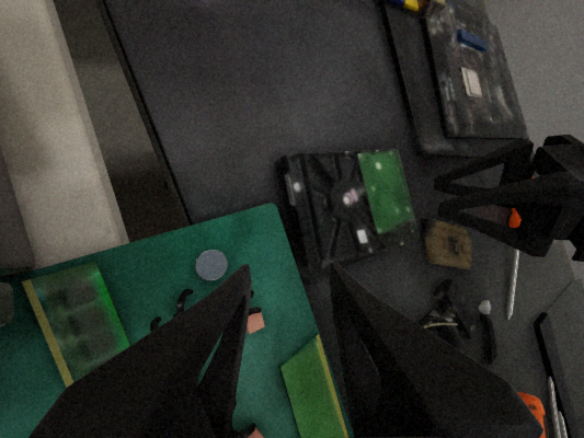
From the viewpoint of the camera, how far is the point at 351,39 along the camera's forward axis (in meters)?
0.273

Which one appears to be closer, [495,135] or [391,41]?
[391,41]

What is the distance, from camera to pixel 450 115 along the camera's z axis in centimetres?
33.3

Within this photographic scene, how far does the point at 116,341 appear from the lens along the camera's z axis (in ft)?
0.407

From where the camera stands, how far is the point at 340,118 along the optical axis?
0.808 feet

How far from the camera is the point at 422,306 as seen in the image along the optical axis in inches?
10.55

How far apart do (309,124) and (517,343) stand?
46.4 centimetres

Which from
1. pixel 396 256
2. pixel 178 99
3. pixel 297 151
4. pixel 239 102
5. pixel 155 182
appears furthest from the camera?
pixel 155 182

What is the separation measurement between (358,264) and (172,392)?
0.674 feet

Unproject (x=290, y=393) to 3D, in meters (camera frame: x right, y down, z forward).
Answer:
(-0.001, 0.124, 0.165)

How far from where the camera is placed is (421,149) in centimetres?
29.8

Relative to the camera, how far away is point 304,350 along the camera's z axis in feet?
0.573

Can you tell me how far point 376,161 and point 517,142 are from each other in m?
0.126

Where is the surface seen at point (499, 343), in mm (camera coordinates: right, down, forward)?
(301, 181, 338)

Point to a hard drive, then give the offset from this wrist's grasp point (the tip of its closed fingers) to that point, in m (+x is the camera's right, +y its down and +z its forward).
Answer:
(320, 197), offset (0.025, -0.045, 0.078)

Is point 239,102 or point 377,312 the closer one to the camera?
point 377,312

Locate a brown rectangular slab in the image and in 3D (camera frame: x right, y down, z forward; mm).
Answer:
(455, 240), at (215, 28, 306)

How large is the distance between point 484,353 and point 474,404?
38.8cm

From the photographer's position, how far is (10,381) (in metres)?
0.107
